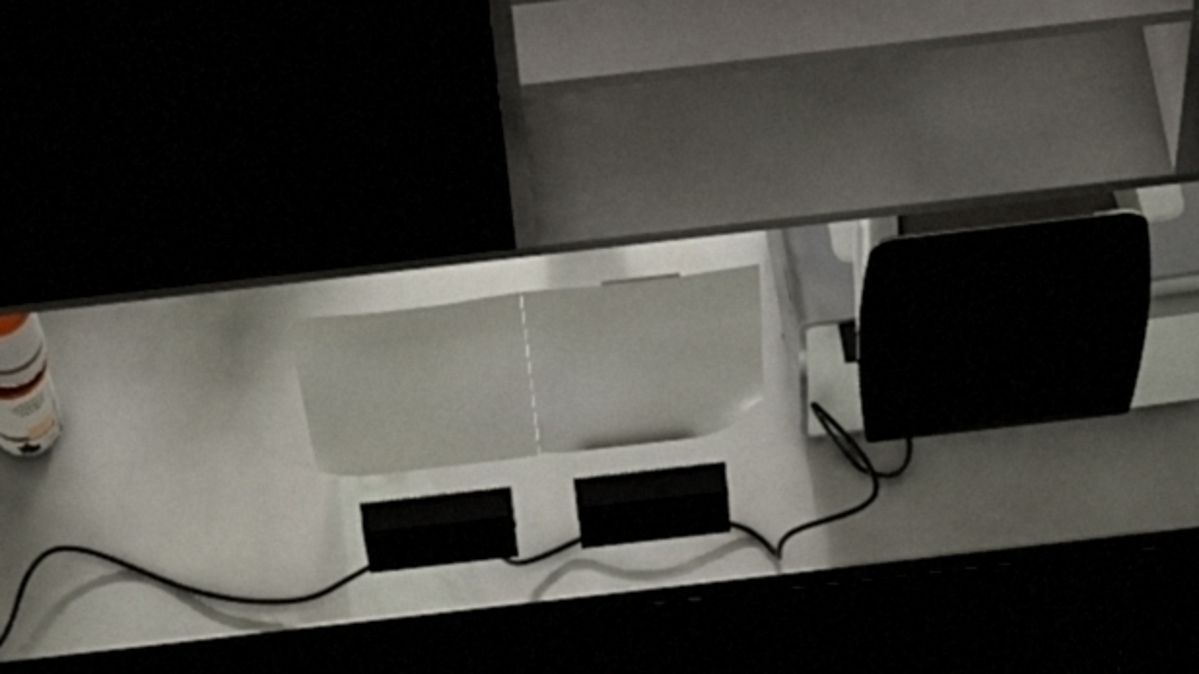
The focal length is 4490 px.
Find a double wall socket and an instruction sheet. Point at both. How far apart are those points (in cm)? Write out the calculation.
Double wall socket: pixel (694, 511), depth ≈ 425.9 cm
Instruction sheet: pixel (587, 391), depth ≈ 411.5 cm
Gap in the image plane ≈ 16.6 cm
Depth gap = 425.9 − 411.5 = 14.4 cm
Straight-line distance = √(gap in the image plane² + depth gap²) = √(16.6² + 14.4²) = 22.0 cm
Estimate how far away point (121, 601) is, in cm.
448.4
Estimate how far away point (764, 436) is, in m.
4.545
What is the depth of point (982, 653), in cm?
464.2
